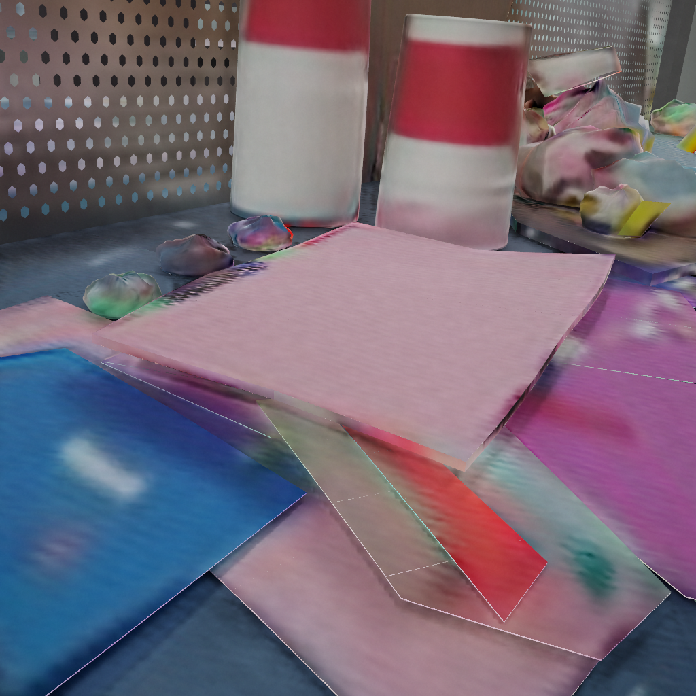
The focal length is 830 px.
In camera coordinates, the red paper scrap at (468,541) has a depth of 17.2 centimetres.
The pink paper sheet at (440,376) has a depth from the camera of 22.8 centimetres.
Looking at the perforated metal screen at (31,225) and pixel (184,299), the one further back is the perforated metal screen at (31,225).
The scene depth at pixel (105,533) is 16.1 centimetres.
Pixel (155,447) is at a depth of 19.8 centimetres.
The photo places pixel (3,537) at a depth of 15.3 centimetres.
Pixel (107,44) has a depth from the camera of 39.6 centimetres.
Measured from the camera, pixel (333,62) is 42.3 centimetres away.
